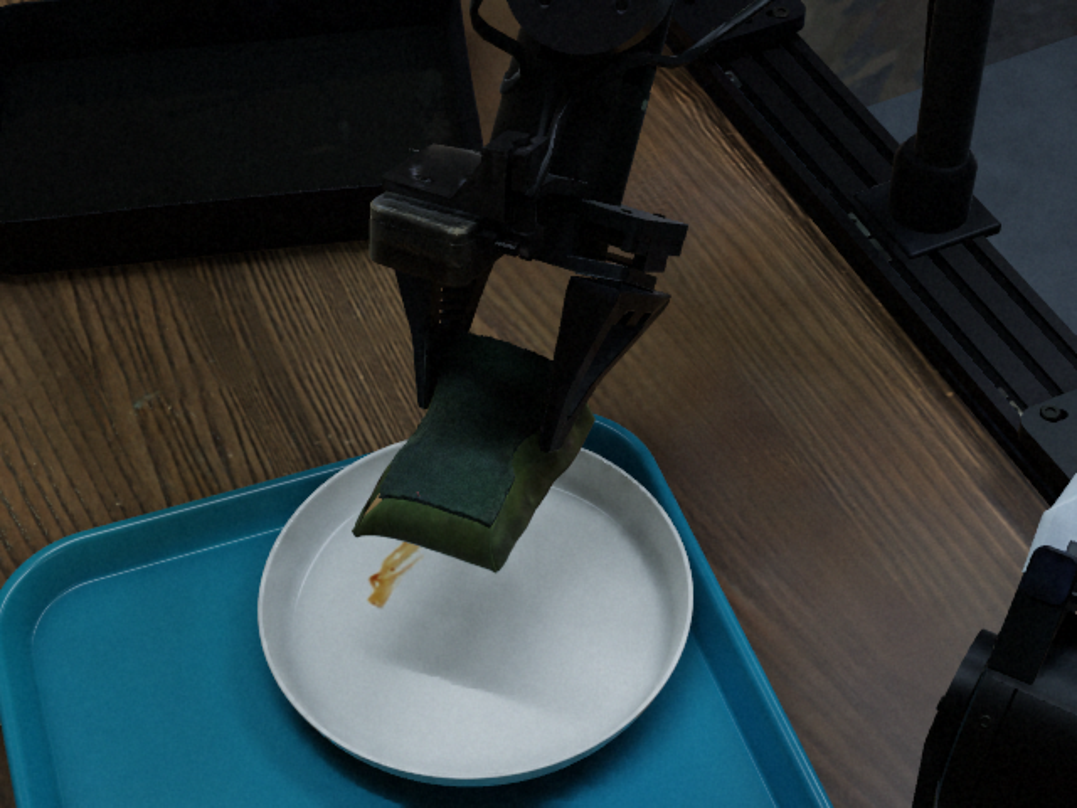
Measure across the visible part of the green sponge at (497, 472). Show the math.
Physical span ≈ 5.8 cm
Endpoints: (417, 428), (544, 498)
Span in pixels = √((544 − 417)² + (498 − 428)²) = 145 px
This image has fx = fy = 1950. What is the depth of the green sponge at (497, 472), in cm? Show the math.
Distance = focal length × physical span ÷ span in pixels = 1950 × 5.8 ÷ 145 = 78.0 cm
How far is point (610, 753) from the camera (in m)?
0.795
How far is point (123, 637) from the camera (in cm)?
84.1
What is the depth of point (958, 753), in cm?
46.1
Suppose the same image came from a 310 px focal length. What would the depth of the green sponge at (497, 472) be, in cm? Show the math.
Distance = focal length × physical span ÷ span in pixels = 310 × 5.8 ÷ 145 = 12.4 cm
